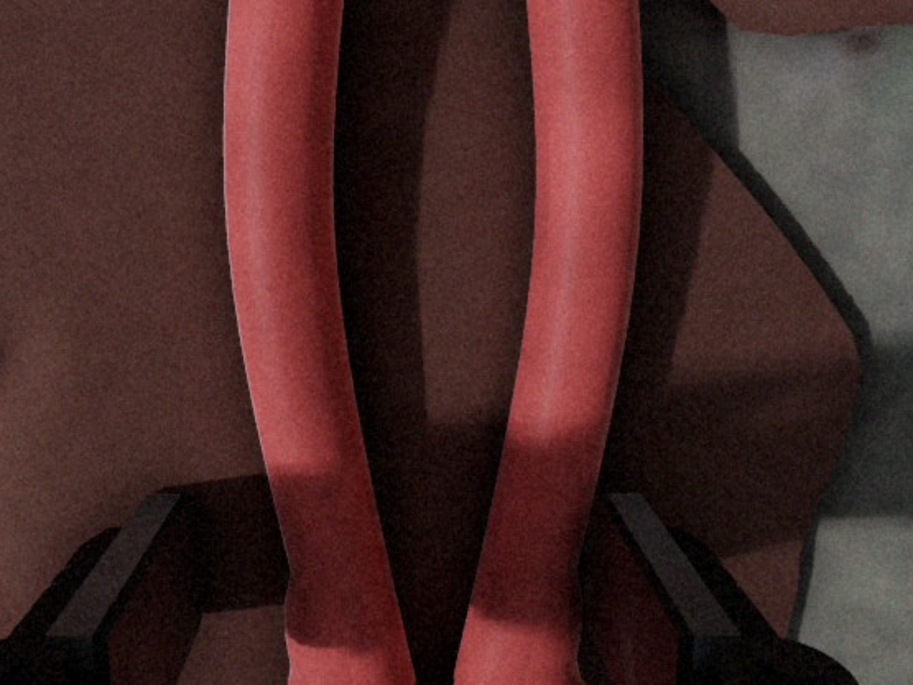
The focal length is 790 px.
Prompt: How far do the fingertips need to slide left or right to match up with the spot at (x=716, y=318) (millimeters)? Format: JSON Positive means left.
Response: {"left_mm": -49}

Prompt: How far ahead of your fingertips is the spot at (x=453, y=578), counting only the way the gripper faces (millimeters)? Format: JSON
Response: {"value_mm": 6}

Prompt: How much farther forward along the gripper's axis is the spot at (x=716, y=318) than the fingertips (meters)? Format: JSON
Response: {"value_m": 0.008}

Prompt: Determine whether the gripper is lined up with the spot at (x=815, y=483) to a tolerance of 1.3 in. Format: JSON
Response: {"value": false}

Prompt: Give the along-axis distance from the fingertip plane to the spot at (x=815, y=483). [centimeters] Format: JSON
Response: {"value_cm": 1.6}

